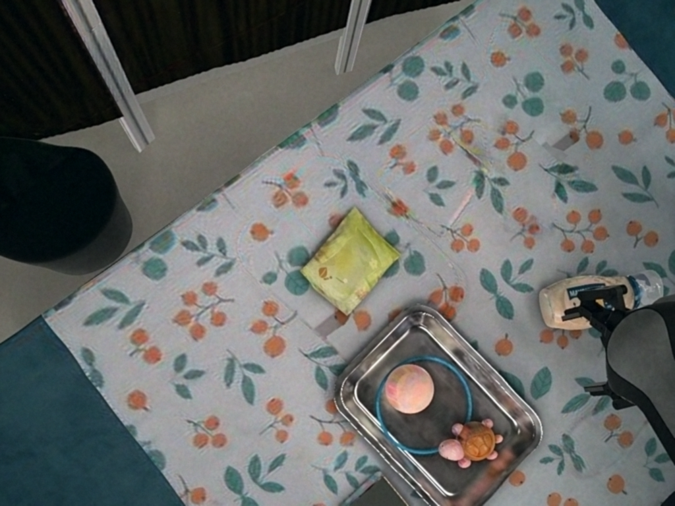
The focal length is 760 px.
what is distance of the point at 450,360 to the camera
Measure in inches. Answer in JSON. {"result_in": 40.9}
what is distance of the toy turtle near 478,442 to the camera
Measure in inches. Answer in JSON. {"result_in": 39.0}
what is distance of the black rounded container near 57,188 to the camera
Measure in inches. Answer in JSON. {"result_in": 55.0}
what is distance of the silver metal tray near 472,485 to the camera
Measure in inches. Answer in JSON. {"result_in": 39.8}
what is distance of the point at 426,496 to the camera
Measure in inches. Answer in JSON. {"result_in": 38.9}
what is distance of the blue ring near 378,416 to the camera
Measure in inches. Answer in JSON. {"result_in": 39.9}
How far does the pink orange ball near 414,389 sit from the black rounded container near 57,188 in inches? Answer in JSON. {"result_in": 31.7}
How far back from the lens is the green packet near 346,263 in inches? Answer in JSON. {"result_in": 40.5}
